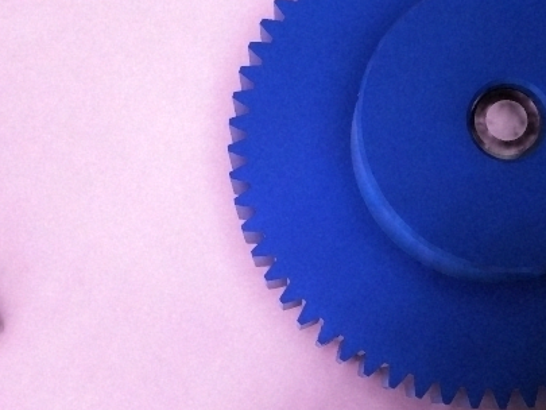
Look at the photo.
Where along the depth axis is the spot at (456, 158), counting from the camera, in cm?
11.0
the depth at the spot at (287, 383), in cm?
12.6
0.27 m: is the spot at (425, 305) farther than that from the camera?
no
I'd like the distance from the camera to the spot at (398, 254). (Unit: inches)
4.7
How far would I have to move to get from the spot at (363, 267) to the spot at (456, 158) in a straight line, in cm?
1.8
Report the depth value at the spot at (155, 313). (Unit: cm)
12.8
